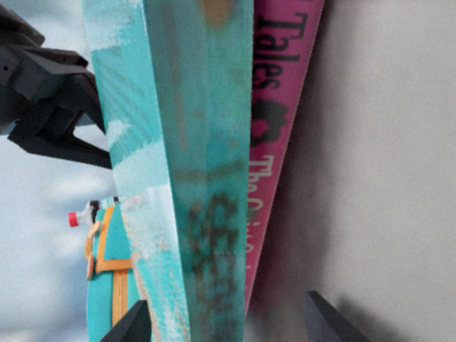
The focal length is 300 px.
| lateral gap from the fingertips to the spot at <267, 331> | Right 0.025 metres |
| TCP correction for the spot at <359, 39> | Right 0.036 metres, then up 0.086 metres |
| finger-to-spot at <256, 300> gap | 0.087 metres |
